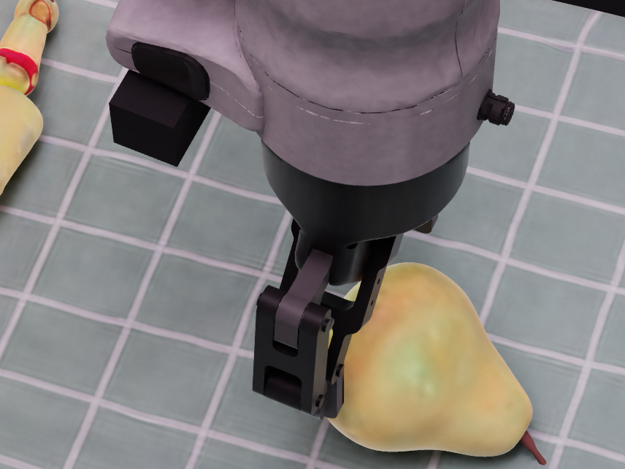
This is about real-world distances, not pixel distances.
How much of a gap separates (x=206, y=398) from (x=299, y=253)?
6.27 inches

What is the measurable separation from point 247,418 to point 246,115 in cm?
23.0

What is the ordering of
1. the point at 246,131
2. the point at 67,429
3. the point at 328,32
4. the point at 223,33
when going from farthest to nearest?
the point at 246,131 > the point at 67,429 > the point at 223,33 > the point at 328,32

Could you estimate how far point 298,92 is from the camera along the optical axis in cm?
90.8

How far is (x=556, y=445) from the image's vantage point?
1.128m

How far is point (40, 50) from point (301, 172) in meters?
0.288

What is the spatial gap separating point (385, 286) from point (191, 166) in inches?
5.85

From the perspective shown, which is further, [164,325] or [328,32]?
[164,325]

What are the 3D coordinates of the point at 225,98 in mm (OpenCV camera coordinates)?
(-30, -46, 949)

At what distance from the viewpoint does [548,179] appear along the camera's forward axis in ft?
3.929

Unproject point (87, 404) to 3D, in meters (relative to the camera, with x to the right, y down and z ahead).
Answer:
(-0.092, 0.070, 1.150)

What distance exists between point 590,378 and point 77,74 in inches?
10.66

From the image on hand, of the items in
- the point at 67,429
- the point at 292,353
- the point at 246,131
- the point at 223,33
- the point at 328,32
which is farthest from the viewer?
the point at 246,131

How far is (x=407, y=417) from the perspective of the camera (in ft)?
3.561

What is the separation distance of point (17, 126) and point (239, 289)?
120mm

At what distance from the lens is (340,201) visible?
38.13 inches

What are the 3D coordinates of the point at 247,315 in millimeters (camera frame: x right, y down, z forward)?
(-27, 34, 1166)

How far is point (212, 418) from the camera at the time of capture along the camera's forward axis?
114.3 centimetres

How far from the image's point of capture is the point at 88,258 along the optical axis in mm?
1187

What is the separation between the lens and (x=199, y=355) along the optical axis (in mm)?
1159

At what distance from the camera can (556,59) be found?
123.1 centimetres

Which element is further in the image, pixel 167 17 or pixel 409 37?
pixel 167 17

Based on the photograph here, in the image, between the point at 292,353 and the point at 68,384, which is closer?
the point at 292,353
